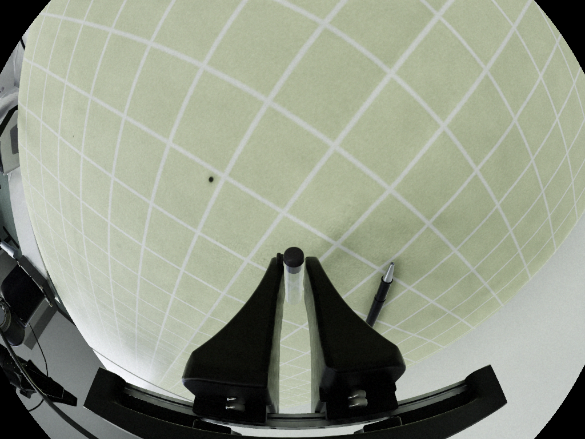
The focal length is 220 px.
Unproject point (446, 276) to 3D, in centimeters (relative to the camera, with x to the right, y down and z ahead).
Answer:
(12.5, 4.6, 14.9)

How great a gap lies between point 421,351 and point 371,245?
0.697 feet

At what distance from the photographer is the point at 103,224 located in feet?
0.48

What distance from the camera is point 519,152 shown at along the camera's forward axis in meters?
0.09

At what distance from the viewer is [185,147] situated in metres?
0.11

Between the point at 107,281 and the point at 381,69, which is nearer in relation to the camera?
the point at 381,69

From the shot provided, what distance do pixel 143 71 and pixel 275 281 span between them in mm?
132

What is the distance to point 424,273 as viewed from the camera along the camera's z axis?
14.8 cm

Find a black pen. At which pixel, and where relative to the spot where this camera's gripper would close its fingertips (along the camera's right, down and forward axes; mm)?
[373, 314], offset (65, 49, 47)

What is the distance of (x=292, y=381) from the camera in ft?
0.96

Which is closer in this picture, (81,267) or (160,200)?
(160,200)

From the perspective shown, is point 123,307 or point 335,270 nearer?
point 335,270

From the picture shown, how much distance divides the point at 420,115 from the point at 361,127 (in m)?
0.03

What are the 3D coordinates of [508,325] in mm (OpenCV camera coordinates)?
(256, 126, 157)

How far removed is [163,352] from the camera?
29.4 centimetres

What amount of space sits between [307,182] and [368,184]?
3.3cm

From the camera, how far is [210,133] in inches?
4.19

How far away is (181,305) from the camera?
0.638 feet
